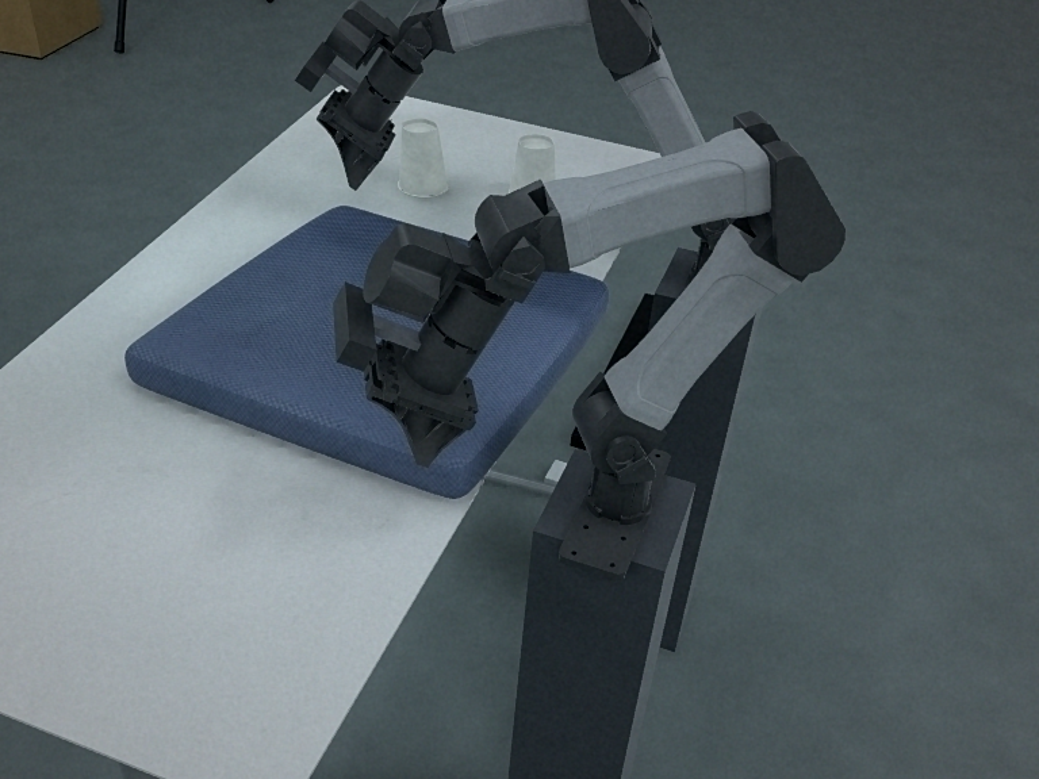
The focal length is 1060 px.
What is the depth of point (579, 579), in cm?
110.5
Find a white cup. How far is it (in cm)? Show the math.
Pixel: (411, 181)
Edges: (423, 117), (423, 197)
Size in the image = 197 − 117 = 80 px
Real size ≈ 11.8 cm
Depth = focal length × real size / size in the image = 1060 × 11.8 / 80 = 156.3 cm
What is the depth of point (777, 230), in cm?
89.7
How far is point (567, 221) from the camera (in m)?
0.858
